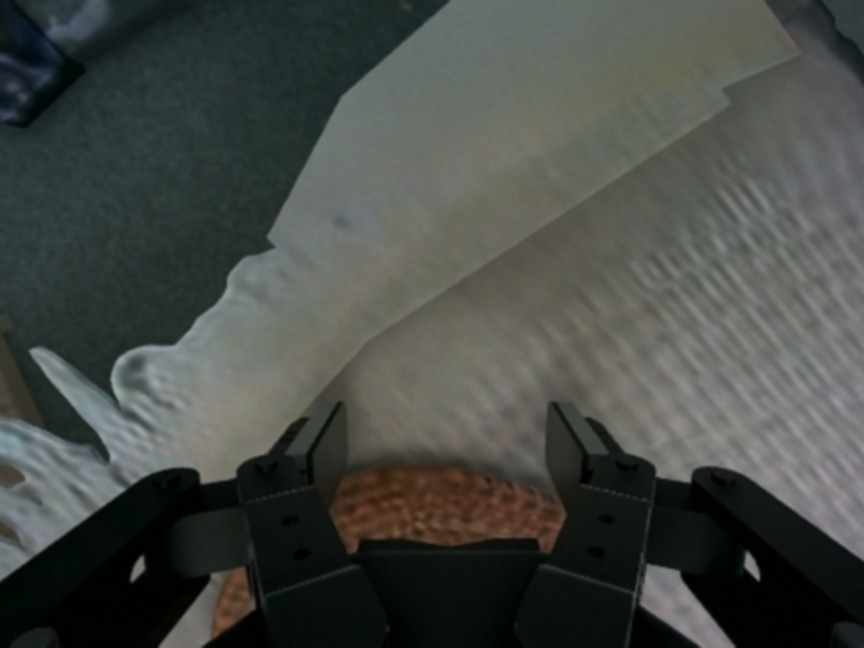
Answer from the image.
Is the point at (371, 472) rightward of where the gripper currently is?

No.

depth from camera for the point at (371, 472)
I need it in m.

~0.16 meters.

